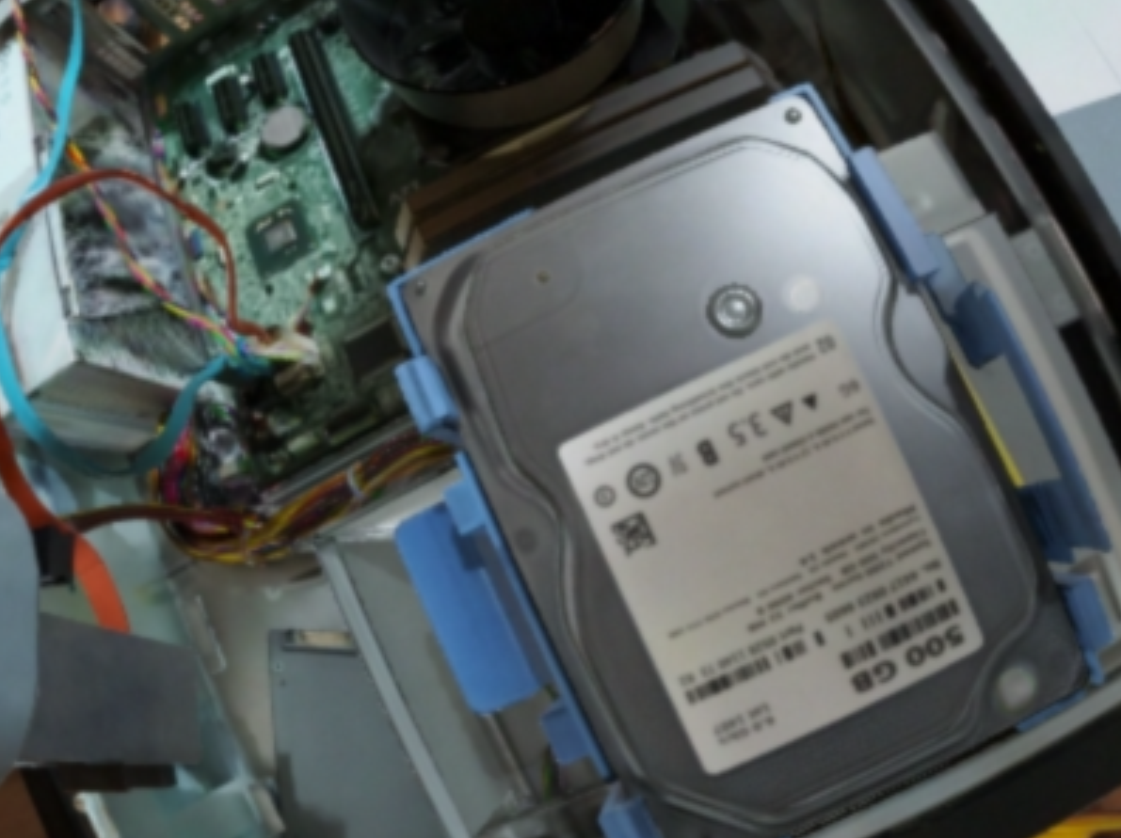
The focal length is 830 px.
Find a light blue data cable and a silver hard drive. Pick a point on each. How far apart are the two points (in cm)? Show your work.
Light blue data cable: pixel (55, 444), depth ≈ 21.8 cm
Silver hard drive: pixel (840, 500), depth ≈ 16.3 cm
Gap across the image ≈ 22.2 cm
Depth gap = 21.8 - 16.3 = 5.5 cm
Total distance = sqrt(gap across the image^2 + depth gap^2) = sqrt(22.2^2 + 5.5^2) = 22.9 cm
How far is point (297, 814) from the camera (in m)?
0.29
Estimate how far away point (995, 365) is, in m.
0.19
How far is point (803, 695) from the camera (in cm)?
16.1
